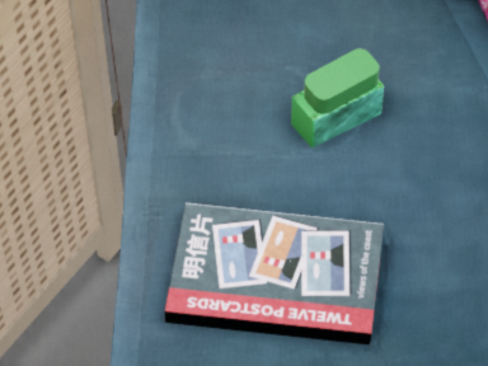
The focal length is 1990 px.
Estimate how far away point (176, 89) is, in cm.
156.2
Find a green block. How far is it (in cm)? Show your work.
Pixel: (329, 106)
Opposite edges: (291, 120), (378, 76)
Apparent span = √((378 - 291)² + (120 - 76)²) = 97 px
Actual span ≈ 7.7 cm
Distance from the camera = focal length · actual span / apparent span = 1990 · 7.7 / 97 = 158.0 cm
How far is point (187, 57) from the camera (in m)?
1.579
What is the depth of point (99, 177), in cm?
220.6
